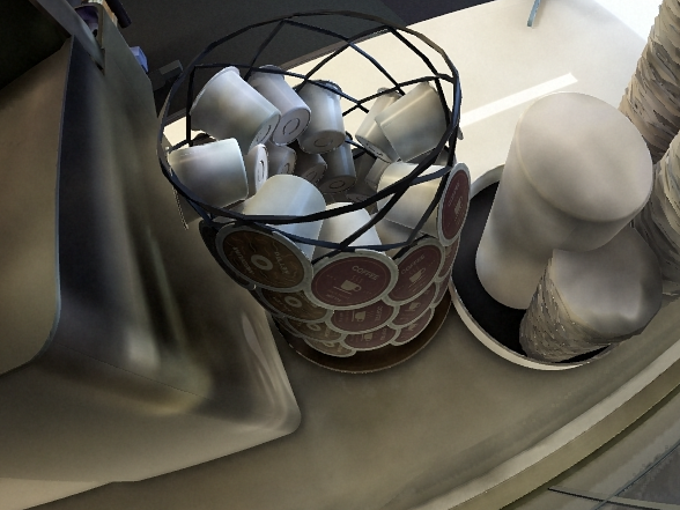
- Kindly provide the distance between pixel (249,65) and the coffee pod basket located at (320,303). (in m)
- 0.167 m
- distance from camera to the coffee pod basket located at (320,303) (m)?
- 0.235 m
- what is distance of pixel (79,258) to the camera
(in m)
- 0.129 m
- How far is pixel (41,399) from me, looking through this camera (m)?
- 0.122 m
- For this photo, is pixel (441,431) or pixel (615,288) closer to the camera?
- pixel (615,288)
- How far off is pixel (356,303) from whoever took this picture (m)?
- 0.240 m
